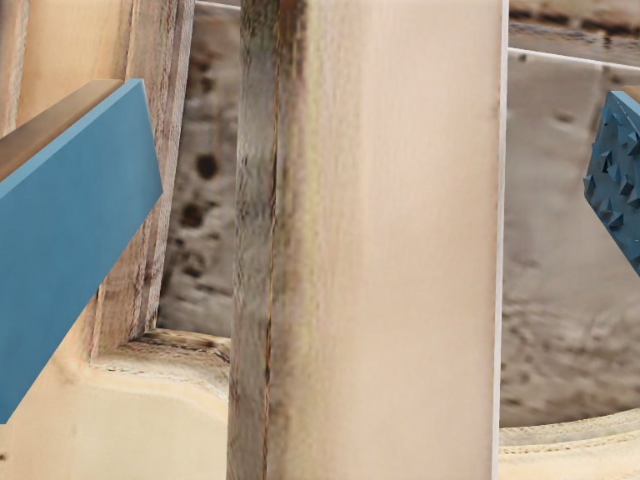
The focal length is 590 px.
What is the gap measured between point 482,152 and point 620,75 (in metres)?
0.13

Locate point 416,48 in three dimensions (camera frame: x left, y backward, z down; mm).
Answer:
(-15, -88, -29)

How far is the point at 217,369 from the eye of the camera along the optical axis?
0.18 meters

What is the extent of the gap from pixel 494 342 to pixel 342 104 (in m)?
0.04

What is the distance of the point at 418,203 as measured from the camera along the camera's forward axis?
0.290 feet

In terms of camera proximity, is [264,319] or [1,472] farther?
[1,472]

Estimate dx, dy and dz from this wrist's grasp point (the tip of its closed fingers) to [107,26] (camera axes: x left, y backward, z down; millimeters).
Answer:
(71, -79, -47)

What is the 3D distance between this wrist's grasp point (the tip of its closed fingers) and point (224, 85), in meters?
0.12

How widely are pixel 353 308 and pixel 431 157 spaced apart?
2.6cm

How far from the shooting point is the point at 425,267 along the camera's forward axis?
0.290 ft

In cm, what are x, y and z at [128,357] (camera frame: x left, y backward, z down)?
(5.8, -18.1, 3.6)

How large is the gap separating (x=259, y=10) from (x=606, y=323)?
0.16 m

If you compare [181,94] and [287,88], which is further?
[181,94]

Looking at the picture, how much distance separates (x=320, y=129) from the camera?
0.09m

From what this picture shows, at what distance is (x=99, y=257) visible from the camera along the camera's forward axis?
80 millimetres

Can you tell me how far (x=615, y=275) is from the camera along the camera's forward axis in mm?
191

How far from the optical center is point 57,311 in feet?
0.23

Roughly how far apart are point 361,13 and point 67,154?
0.155 feet

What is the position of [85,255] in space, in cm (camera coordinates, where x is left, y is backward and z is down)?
(3.0, -7.6, 0.2)

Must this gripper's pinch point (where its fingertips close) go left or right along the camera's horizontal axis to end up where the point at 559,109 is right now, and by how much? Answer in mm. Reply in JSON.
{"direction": "right", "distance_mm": 71}

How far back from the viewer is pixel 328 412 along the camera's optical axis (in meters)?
0.09

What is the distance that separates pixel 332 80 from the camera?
0.294ft

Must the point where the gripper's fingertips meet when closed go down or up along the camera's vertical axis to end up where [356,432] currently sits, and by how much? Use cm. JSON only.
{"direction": "down", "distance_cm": 4.6}

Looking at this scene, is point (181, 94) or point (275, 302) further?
point (181, 94)
